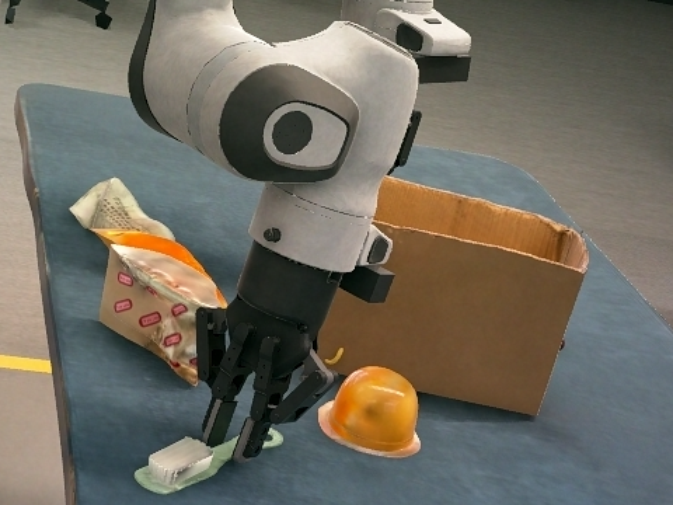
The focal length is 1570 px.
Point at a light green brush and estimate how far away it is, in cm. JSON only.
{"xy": [198, 460], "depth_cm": 120.9}
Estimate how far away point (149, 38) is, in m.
1.19
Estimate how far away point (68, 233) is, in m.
1.62
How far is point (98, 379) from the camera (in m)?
1.33
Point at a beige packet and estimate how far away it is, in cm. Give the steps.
Pixel: (159, 291)
Edges: (144, 347), (171, 256)
Span in the image = sqrt((171 - 144)^2 + (347 - 256)^2) = 95 px
True span ≈ 8.5 cm
Distance = focal length * true span / span in the image = 1570 * 8.5 / 95 = 140.5 cm
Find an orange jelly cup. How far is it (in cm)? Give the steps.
Pixel: (362, 411)
Edges: (318, 412), (417, 412)
Span in the image = 417 - 318 = 99 px
True span ≈ 8.9 cm
Distance = focal length * true span / span in the image = 1570 * 8.9 / 99 = 141.1 cm
